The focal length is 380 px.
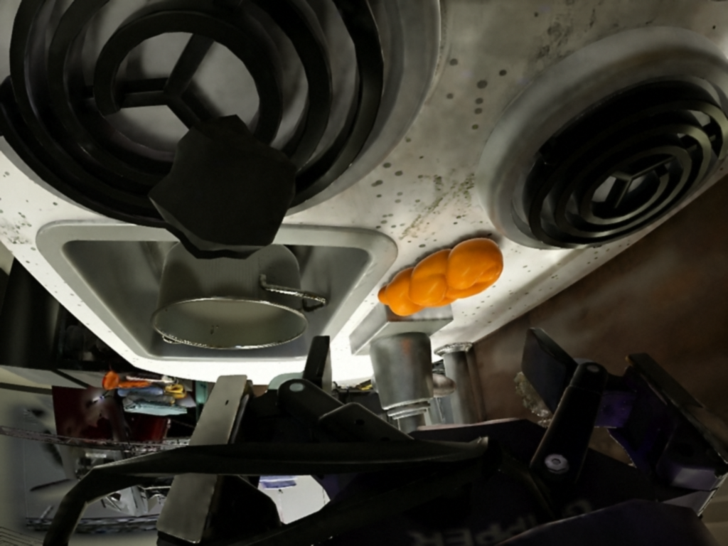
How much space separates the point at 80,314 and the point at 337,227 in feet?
0.68

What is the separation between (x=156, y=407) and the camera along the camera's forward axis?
0.95 m

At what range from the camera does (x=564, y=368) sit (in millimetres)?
120

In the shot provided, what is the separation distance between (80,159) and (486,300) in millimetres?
271

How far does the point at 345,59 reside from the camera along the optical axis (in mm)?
82

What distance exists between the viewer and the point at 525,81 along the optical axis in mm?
98

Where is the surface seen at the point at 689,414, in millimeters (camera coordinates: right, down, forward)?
(92, 40, 72)

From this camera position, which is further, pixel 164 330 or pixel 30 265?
pixel 164 330

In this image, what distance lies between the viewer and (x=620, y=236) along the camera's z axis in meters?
0.16

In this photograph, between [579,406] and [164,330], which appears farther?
[164,330]

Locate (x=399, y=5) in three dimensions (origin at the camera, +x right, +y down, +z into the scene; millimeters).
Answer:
(7, -56, 64)

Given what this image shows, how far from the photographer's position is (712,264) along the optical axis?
15.7cm

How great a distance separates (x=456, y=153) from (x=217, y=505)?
0.13 m

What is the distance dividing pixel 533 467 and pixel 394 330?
0.629ft

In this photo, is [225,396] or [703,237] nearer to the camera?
[225,396]

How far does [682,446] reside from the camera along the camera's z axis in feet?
0.22

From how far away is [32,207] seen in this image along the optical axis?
4.41 inches
